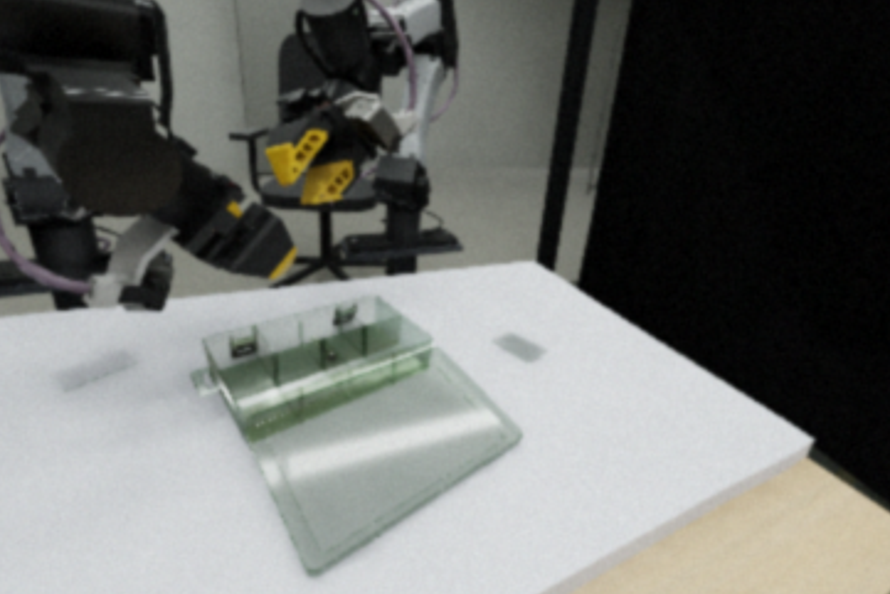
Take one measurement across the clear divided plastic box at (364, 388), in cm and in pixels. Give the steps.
Real size ≈ 18.8 cm
Edges: (256, 460), (433, 344)
Size in pixels = sqrt((433 - 256)^2 + (460 - 344)^2) = 212 px
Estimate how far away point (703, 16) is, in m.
1.386
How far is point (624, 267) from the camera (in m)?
1.767
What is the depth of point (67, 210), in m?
0.242
